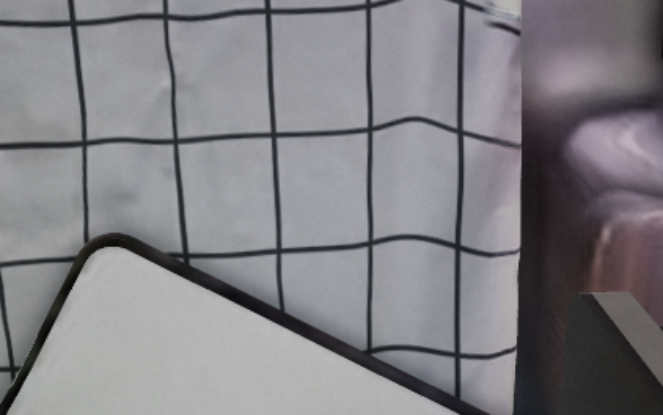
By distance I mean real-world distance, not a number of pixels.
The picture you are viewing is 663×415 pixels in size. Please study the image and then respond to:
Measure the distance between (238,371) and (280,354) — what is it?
0.019 metres

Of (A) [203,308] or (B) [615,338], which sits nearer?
(B) [615,338]

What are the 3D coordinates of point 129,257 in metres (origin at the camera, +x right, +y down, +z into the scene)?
(-0.081, 0.020, 0.433)

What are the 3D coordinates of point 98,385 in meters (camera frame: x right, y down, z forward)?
(-0.097, 0.074, 0.449)

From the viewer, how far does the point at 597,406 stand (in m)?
0.137

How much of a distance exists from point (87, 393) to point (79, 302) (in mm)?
41

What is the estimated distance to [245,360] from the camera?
44.9cm

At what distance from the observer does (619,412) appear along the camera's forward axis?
0.129 m

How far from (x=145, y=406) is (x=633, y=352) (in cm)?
35.1

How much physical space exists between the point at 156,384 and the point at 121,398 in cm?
1.6

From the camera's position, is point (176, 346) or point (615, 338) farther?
point (176, 346)

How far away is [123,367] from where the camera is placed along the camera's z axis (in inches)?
17.60

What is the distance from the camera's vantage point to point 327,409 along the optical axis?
0.458 m

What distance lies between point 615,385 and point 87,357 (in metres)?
0.345

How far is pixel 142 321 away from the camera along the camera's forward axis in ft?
1.448

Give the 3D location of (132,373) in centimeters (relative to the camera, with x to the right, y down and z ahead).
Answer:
(-8.2, 6.9, 44.8)

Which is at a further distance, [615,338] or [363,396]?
[363,396]

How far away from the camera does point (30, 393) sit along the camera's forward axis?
1.472ft

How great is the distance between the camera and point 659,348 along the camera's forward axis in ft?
0.421

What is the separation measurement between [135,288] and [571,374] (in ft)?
1.015

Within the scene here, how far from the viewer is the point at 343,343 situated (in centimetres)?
45.3
